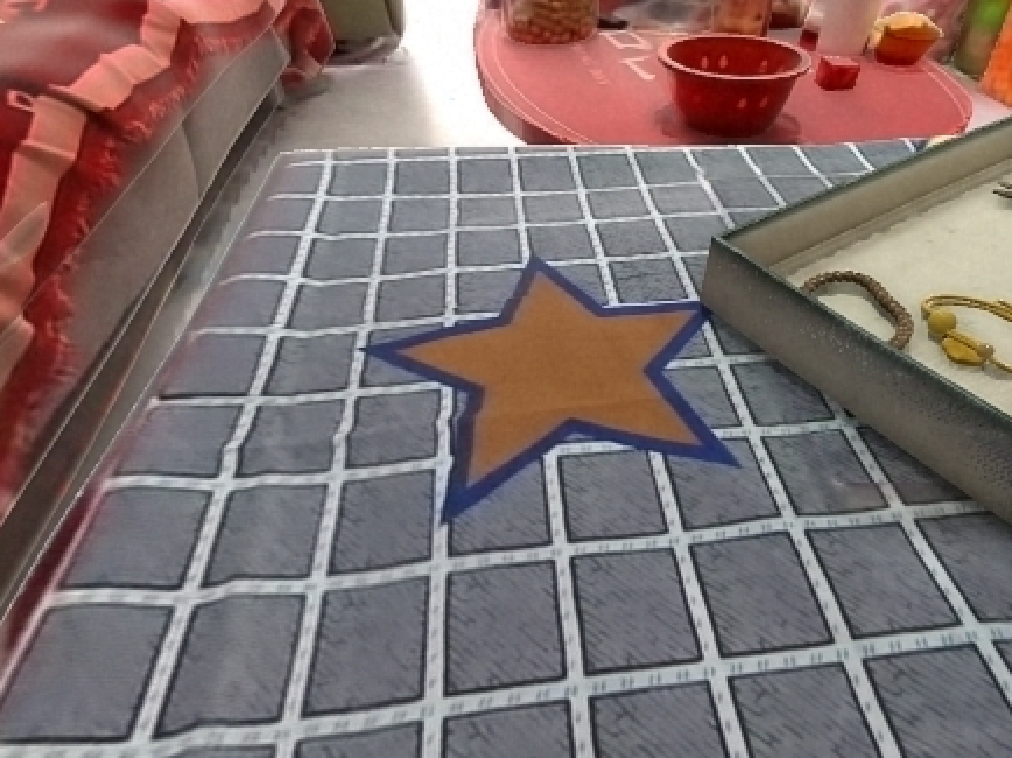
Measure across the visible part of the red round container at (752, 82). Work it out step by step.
Actual size ≈ 14.0 cm
Edges: (669, 86), (794, 86)
Size in pixels = 794 - 669 = 125 px
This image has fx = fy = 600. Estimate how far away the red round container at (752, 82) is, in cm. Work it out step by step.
Depth = focal length × actual size / size in pixels = 600 × 14.0 / 125 = 67.2 cm
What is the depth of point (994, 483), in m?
0.20
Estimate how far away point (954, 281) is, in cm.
29.4
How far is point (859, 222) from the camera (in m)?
0.33
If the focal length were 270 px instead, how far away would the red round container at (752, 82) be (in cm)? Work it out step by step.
Depth = focal length × actual size / size in pixels = 270 × 14.0 / 125 = 30.2 cm
